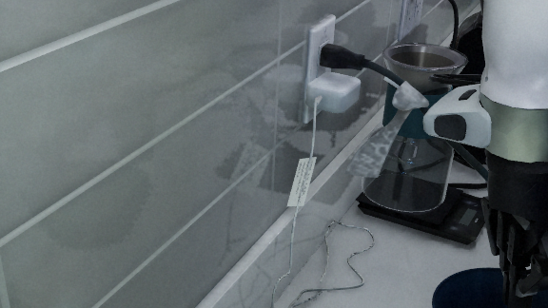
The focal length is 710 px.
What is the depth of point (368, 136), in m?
1.078
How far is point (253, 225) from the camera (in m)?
0.787
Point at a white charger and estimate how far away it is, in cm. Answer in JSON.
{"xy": [341, 86], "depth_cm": 81.0}
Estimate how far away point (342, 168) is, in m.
0.993
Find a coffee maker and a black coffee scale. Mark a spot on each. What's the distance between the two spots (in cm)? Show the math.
Coffee maker: at (429, 55), depth ≈ 100.3 cm
Black coffee scale: at (448, 217), depth ≈ 104.1 cm
Gap across the image ≈ 23.2 cm
Depth gap = 104.1 − 100.3 = 3.8 cm
Straight-line distance = √(gap across the image² + depth gap²) = √(23.2² + 3.8²) = 23.5 cm
